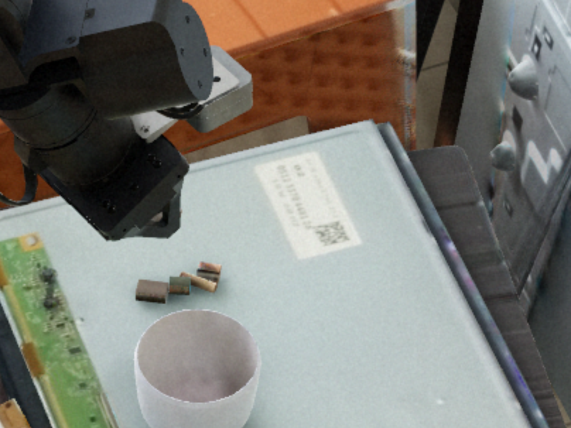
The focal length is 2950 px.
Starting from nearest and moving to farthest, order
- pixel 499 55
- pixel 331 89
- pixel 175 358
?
pixel 175 358 → pixel 331 89 → pixel 499 55

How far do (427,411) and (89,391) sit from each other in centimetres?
21.9

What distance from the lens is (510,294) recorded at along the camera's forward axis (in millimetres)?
2003

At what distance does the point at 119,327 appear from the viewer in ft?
6.375

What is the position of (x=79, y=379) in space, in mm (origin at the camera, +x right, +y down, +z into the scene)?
(-133, 107, 1911)

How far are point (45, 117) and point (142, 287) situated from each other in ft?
1.002

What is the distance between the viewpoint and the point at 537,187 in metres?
2.332

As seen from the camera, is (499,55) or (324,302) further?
(499,55)

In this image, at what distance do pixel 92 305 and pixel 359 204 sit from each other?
205 millimetres

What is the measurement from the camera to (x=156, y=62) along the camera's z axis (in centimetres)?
163.8

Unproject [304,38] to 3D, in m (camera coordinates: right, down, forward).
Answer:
(0.014, -0.128, 2.163)

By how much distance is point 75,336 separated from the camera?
1935 millimetres

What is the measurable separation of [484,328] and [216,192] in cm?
21.0

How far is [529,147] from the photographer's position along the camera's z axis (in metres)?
2.333

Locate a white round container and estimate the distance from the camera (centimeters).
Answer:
(197, 349), 190.5 centimeters

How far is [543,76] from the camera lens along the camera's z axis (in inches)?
89.80

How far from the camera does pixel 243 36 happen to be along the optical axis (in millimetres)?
2148
